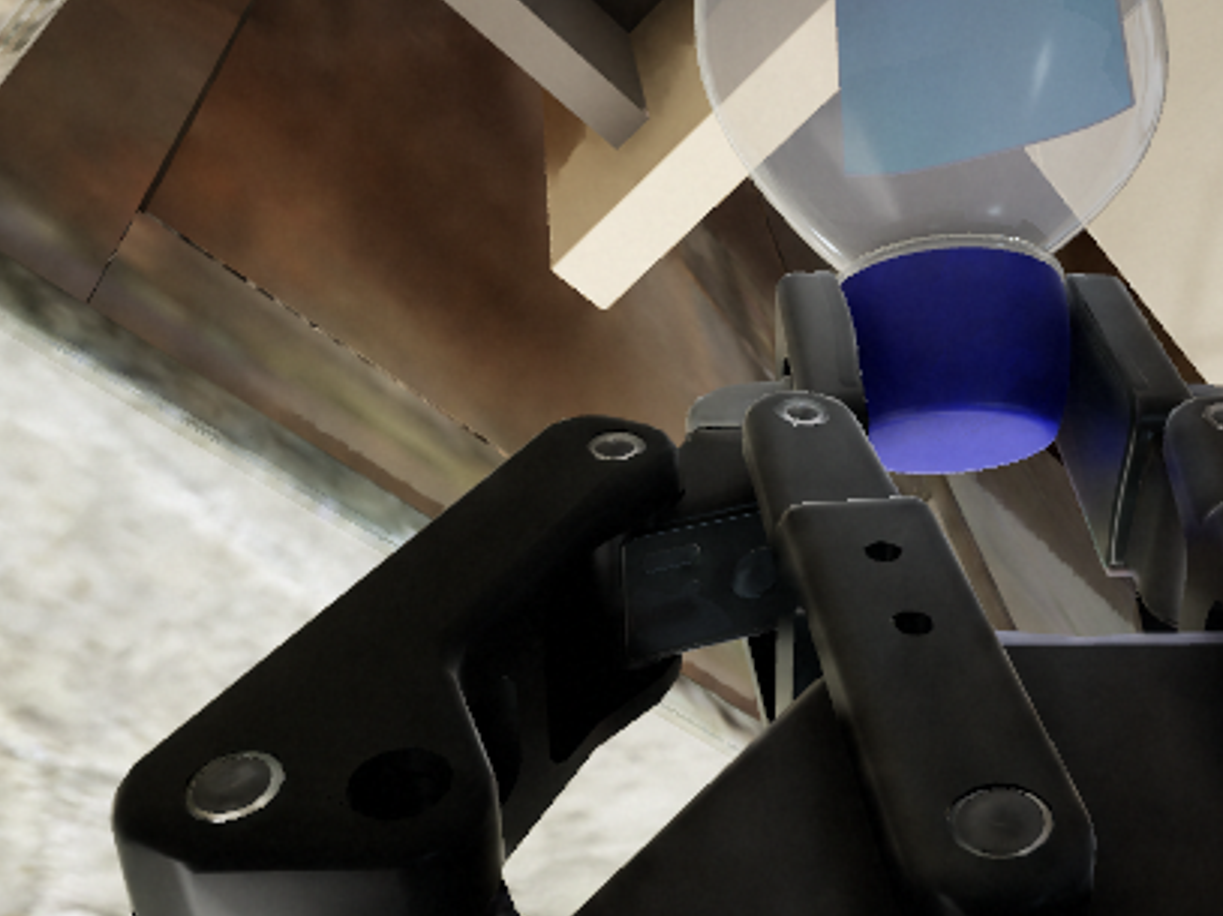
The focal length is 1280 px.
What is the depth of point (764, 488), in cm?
11.4
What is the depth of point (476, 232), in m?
0.53
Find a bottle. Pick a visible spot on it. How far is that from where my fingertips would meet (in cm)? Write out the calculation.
Where the fingertips would meet: at (940, 344), depth ≈ 17.2 cm
Bottle: at (927, 7), depth ≈ 15.2 cm
Ahead = object depth - fingertip depth = 15.2 - 17.2 = -2.0 cm
Right of the fingertips ≈ -0.4 cm
Down from the fingertips ≈ -4.0 cm
Total distance = √(ahead² + right² + down²) = √((-2.0)² + (-0.4)² + (-4.0)²) = 4.5 cm
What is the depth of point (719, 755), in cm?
35.9
